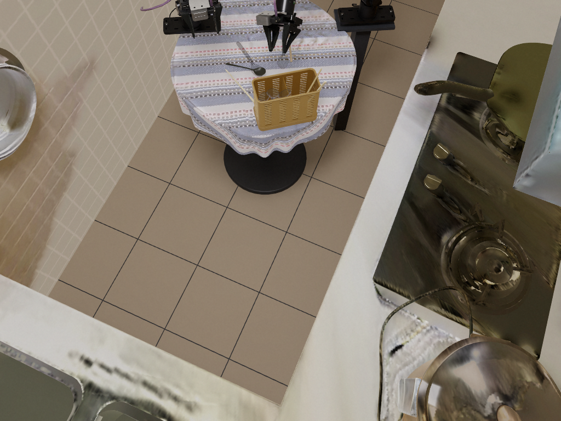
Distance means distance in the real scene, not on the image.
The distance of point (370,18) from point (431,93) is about 0.6m.
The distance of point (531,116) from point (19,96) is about 1.4m.
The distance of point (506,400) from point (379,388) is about 0.3m.
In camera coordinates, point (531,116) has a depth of 1.2m.
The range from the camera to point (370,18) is 1.6m.
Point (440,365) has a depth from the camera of 0.9m.
